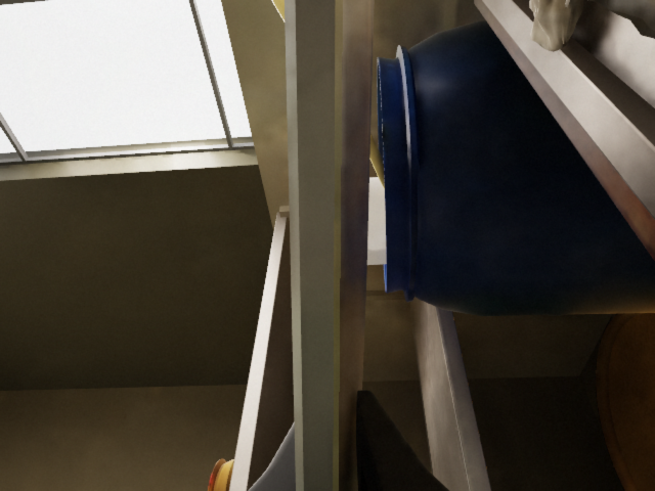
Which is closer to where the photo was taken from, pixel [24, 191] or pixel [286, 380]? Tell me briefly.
Pixel [286, 380], I think.
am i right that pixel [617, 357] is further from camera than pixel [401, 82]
yes
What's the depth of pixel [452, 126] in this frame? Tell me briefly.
71.5 cm.
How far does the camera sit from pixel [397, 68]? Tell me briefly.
It's 83.4 cm away.
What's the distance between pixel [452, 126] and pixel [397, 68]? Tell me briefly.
Around 19.1 cm.
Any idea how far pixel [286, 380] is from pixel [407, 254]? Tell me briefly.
Estimated: 68.8 cm.
